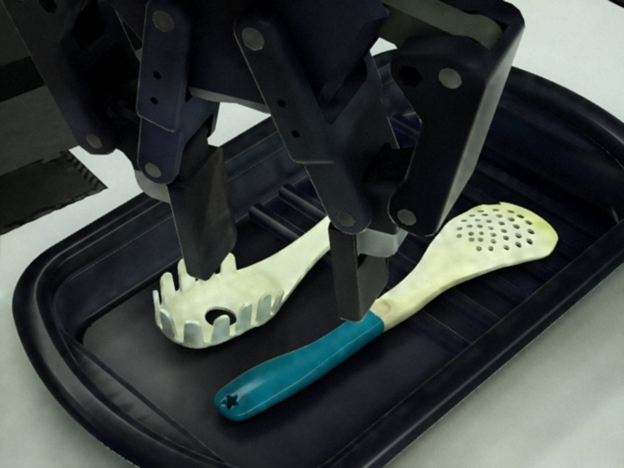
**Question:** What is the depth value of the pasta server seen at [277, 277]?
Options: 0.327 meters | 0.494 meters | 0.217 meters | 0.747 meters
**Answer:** 0.494 meters

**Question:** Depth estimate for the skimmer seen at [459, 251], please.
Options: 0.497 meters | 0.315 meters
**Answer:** 0.497 meters

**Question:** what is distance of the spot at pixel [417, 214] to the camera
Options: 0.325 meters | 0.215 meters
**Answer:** 0.325 meters

